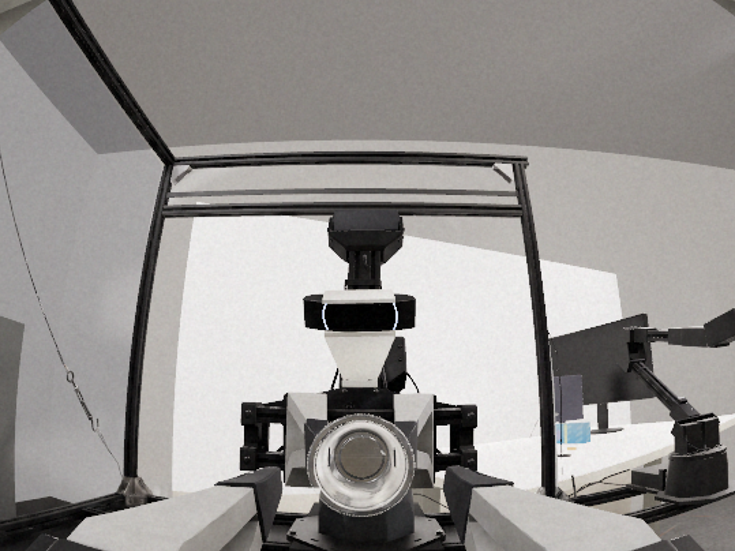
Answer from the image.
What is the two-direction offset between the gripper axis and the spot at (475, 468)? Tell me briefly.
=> It's 6.9 cm right and 5.9 cm down.
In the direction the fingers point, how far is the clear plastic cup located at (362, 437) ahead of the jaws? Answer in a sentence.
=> Moving straight along its axis, the tool tip reaches the level of the clear plastic cup located at (362, 437) after 5.8 cm.
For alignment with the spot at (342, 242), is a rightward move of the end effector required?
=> nope
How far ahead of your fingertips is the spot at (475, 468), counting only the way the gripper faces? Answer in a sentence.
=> In the gripper's forward direction, the gap from the tips to the spot at (475, 468) measures 9.9 cm.
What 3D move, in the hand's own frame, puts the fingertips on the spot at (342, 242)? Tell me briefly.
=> Go 2.9 cm left, 5.8 cm up and 42.7 cm forward.
